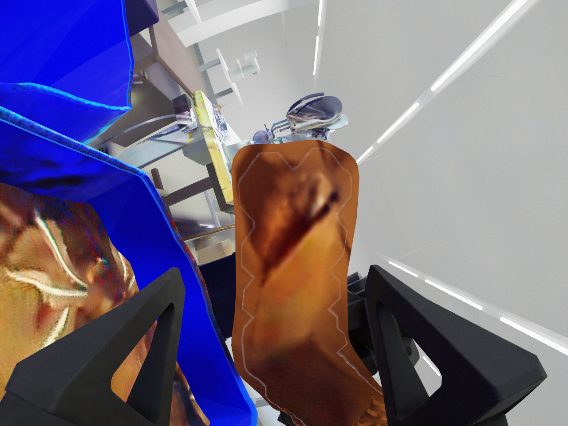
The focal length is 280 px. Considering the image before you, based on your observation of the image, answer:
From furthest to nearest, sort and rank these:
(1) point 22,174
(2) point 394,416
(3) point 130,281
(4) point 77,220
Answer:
1. (3) point 130,281
2. (4) point 77,220
3. (1) point 22,174
4. (2) point 394,416

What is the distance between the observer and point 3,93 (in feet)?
0.46

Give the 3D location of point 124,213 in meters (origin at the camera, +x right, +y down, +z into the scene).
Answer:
(-0.273, 0.001, 0.416)

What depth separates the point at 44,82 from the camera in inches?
17.28

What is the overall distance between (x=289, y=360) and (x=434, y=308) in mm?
81

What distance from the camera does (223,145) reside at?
1.11 m

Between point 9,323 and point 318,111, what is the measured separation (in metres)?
0.90

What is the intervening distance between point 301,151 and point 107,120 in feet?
1.37

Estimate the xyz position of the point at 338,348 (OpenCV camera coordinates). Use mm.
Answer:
(27, 67, 123)

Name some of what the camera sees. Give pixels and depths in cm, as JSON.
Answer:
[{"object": "grey sewing machine", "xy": [307, 116], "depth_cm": 84.2}, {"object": "brown board", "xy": [185, 239], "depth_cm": 122.5}]

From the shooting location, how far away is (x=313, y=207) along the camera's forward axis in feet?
0.34

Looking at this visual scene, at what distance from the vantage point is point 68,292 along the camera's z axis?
0.28m

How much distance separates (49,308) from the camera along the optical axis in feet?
0.75

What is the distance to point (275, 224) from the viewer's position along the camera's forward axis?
10.2 cm

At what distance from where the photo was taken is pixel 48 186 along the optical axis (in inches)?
11.42

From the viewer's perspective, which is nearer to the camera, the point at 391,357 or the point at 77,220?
the point at 391,357

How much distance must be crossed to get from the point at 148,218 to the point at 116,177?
9.6 cm
